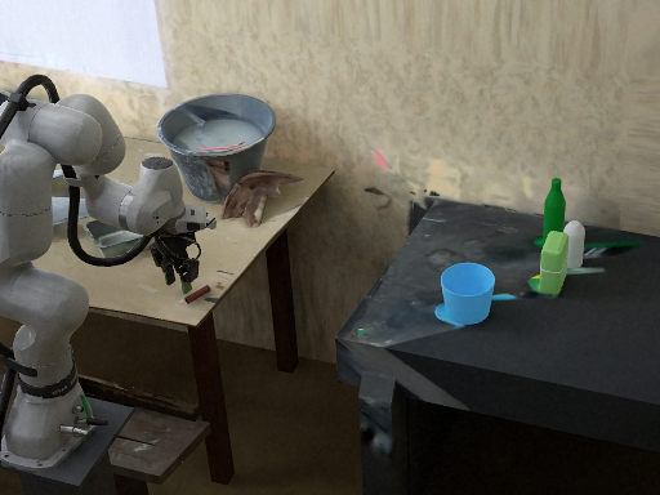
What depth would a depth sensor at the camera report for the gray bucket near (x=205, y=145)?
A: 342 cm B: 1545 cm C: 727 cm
A
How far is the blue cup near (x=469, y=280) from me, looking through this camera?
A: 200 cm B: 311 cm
B
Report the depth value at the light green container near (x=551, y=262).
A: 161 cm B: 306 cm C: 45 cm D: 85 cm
B
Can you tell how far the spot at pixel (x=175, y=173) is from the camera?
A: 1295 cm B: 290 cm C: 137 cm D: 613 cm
B
